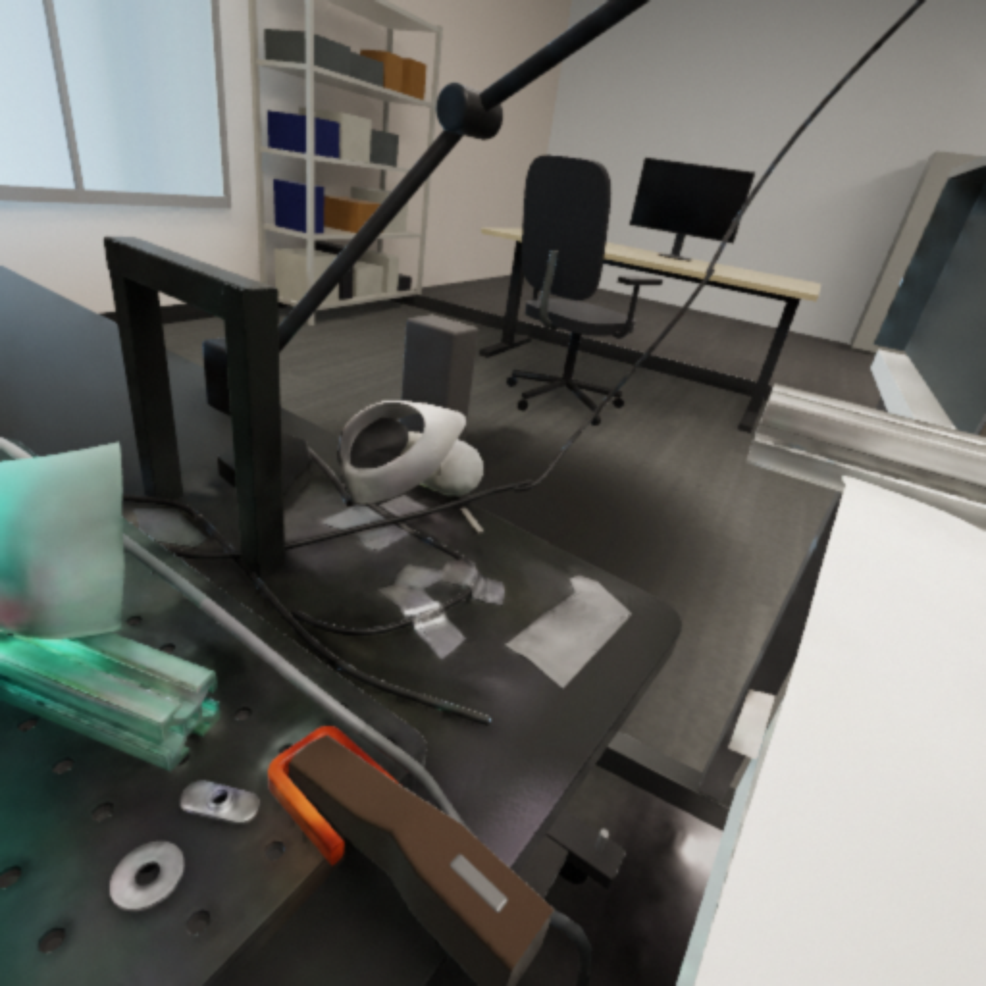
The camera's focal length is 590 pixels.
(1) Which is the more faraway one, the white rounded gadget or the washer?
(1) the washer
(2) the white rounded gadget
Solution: (2)
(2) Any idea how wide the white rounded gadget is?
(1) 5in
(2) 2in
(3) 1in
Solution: (2)
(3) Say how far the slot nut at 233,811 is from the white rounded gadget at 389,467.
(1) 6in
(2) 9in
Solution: (2)
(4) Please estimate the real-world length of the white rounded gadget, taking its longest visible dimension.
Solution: 4in
